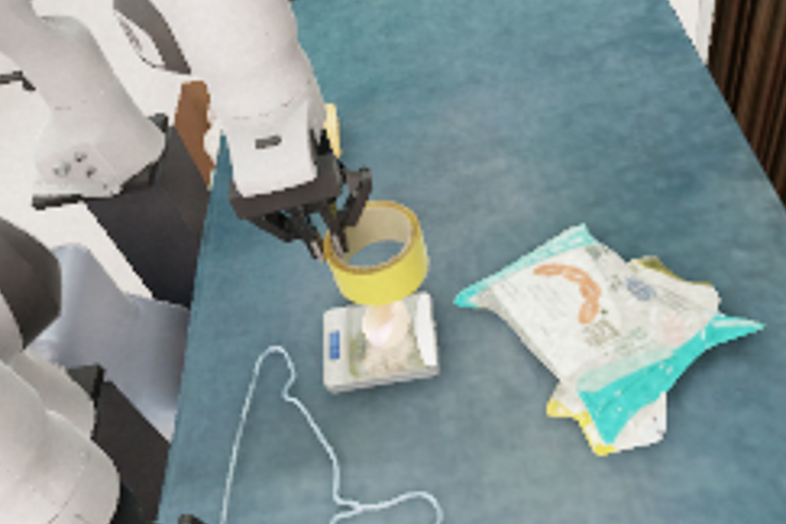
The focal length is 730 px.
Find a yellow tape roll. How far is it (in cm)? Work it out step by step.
Position in the image: (396, 270)
Edge pixels: (333, 276), (419, 233)
Span in the image = √((419 - 333)² + (276 - 233)²) = 96 px
Physical span ≈ 9.7 cm
Distance from the camera = focal length · physical span / span in the image = 730 · 9.7 / 96 = 73.8 cm
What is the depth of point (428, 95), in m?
1.096
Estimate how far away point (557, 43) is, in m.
1.097
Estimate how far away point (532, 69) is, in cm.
107.3
